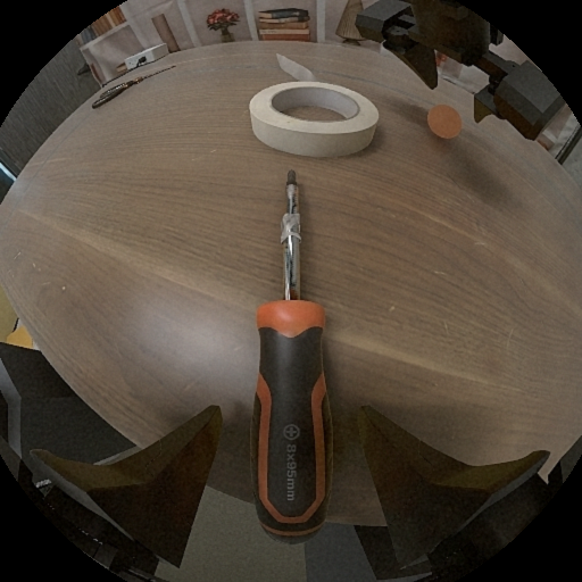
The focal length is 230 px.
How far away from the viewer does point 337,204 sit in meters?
0.146

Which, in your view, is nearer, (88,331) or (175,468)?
(175,468)

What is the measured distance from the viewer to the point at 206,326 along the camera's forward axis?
121 mm

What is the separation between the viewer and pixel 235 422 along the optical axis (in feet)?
0.346

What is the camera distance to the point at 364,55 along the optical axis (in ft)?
0.949

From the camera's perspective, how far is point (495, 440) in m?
0.093

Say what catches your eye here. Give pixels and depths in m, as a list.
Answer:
- scissors [136,82]: 0.270 m
- screwdriver [289,415]: 0.077 m
- orange ball [446,122]: 0.153 m
- masking tape [365,117]: 0.148 m

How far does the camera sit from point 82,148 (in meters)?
0.197

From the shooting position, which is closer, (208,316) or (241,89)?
(208,316)

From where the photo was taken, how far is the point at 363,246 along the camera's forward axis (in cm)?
13.6

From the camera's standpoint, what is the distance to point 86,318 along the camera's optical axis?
12.1 centimetres

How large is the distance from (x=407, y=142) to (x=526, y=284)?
0.581 ft

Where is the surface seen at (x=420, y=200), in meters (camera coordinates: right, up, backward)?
(0.100, 0.070, -0.149)

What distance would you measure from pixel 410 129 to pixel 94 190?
34.3cm

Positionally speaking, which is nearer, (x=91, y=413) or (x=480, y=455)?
(x=480, y=455)

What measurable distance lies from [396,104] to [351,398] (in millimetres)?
326

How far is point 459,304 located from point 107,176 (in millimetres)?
334

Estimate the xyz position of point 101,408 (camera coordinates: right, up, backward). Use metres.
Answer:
(-0.127, -0.079, -0.102)
